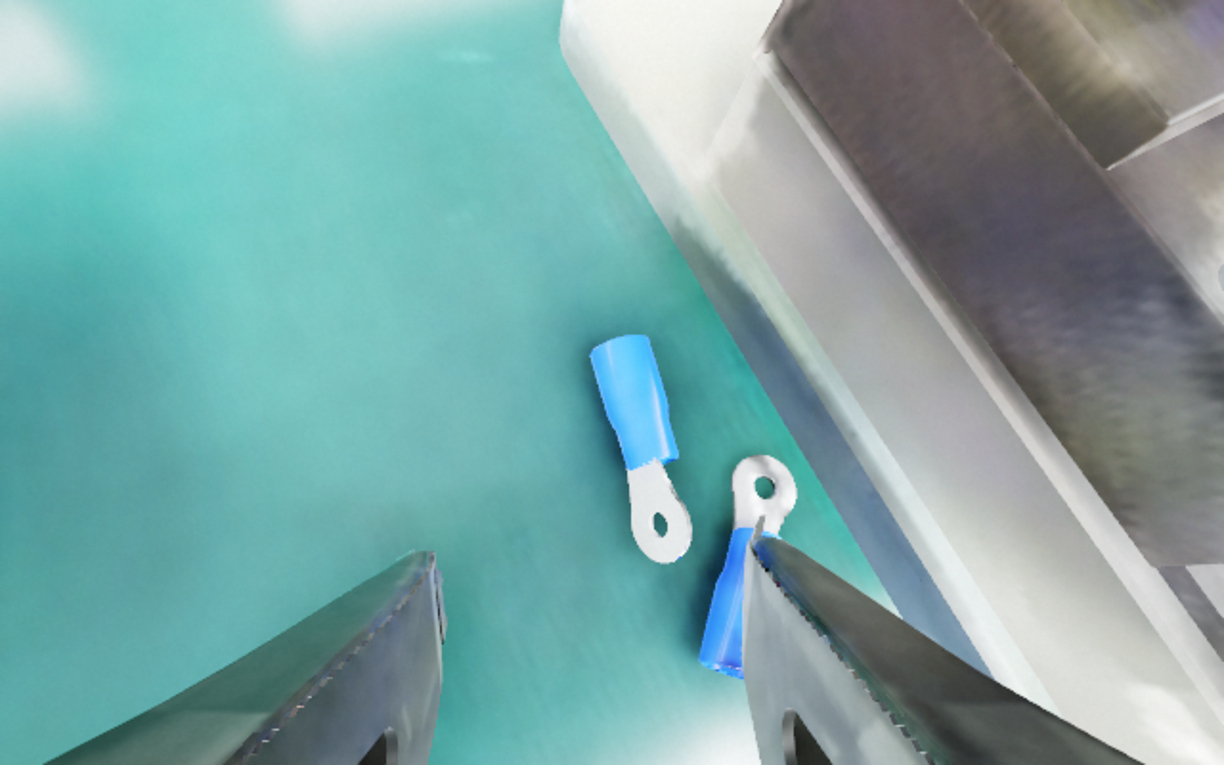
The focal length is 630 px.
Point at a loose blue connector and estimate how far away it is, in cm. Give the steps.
Location: (637, 419)
Endpoints: (618, 336), (673, 561)
Apparent span = √((673 - 618)² + (561 - 336)²) = 232 px
Physical span ≈ 4.3 cm
Distance from the camera = focal length · physical span / apparent span = 630 · 4.3 / 232 = 11.7 cm
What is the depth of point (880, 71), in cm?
9.5
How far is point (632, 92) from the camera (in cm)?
14.0
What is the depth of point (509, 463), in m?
0.122
